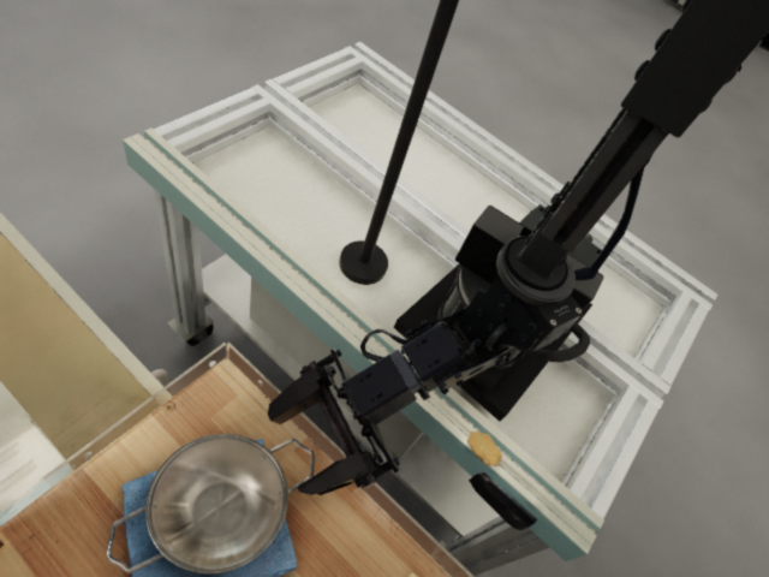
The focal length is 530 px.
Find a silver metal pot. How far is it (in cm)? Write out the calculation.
Position in the image: (231, 491)
Edges: (162, 465), (264, 550)
Apparent span = sqrt((264 - 162)^2 + (550 - 465)^2) = 133 px
Real span: about 9.3 cm
Distance = focal length * real span / apparent span = 530 * 9.3 / 133 = 37.1 cm
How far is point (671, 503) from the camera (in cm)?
106.1
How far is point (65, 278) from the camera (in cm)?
103.7
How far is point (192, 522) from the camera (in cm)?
38.6
